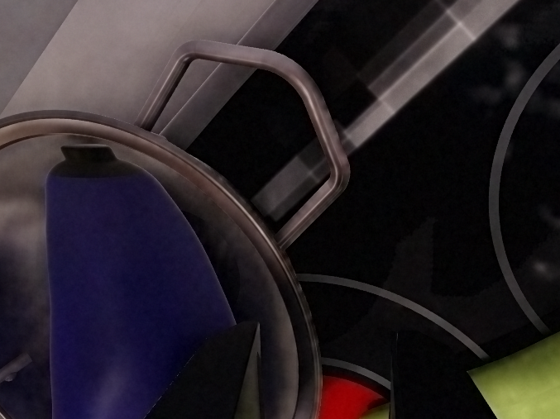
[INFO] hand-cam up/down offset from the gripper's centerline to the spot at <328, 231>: Up by 0.6 in.
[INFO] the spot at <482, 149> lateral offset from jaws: Right by 1.2 in.
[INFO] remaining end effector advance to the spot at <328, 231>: 1.1 in.
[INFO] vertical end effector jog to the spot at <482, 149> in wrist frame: Up by 1.5 in.
